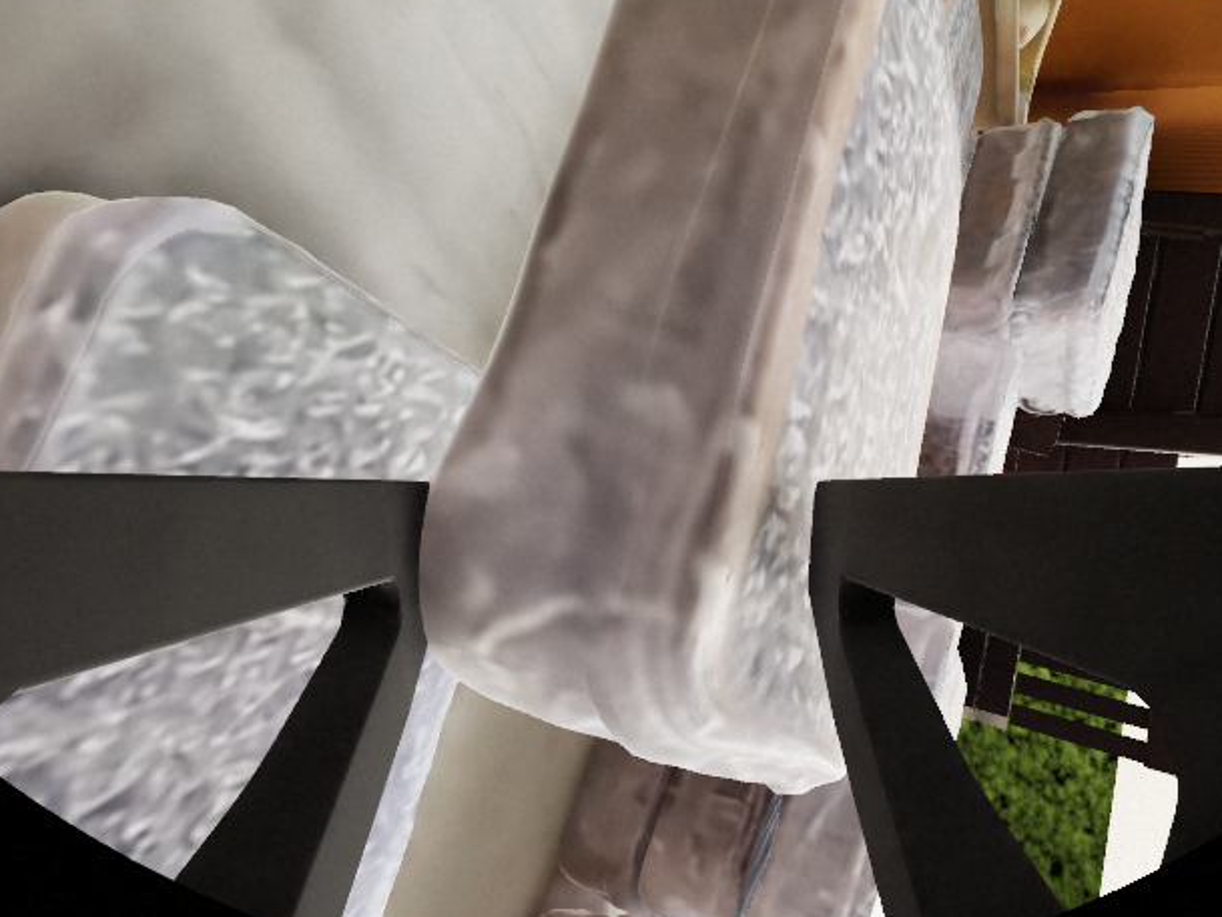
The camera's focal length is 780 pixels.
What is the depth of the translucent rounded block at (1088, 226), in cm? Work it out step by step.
Real size ~ 15.9 cm
Endpoints: (1043, 415), (1116, 110)
Size in the image = sqrt((1116 - 1043)**2 + (415 - 110)**2) = 314 px
Distance = focal length * real size / size in the image = 780 * 15.9 / 314 = 39.5 cm
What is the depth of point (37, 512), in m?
0.035
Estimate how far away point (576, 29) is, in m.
0.236
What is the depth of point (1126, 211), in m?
0.371
